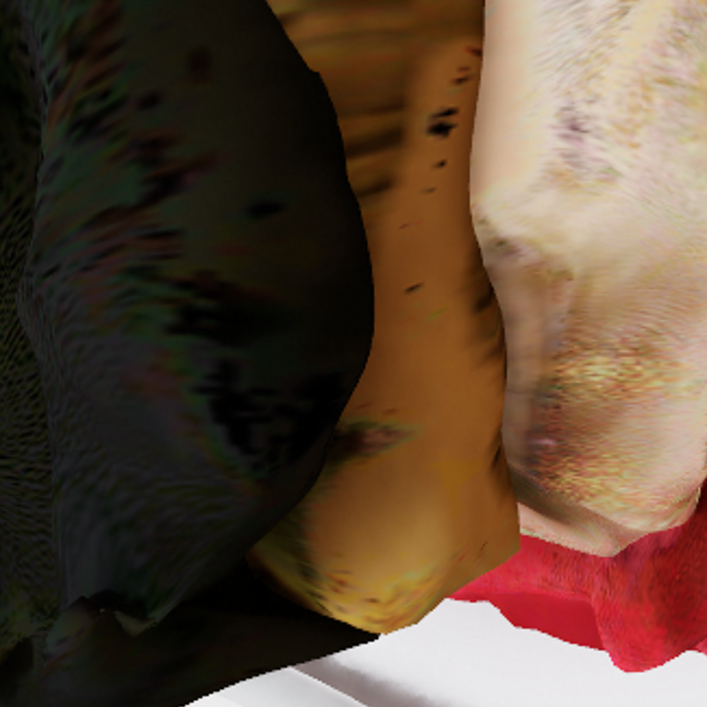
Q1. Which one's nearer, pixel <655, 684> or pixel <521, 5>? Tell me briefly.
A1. Of pixel <655, 684> and pixel <521, 5>, the one in front from the camera's view is pixel <521, 5>.

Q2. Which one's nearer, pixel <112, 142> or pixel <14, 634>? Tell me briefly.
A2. Of pixel <112, 142> and pixel <14, 634>, the one in front from the camera's view is pixel <112, 142>.

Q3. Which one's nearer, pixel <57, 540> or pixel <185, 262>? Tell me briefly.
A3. Of pixel <57, 540> and pixel <185, 262>, the one in front from the camera's view is pixel <185, 262>.

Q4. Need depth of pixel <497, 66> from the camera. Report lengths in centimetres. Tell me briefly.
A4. Pixel <497, 66> has a depth from the camera of 18.9 centimeters.

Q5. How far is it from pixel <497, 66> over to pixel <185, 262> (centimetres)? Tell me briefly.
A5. The real-world distance between pixel <497, 66> and pixel <185, 262> is approximately 6.2 centimeters.

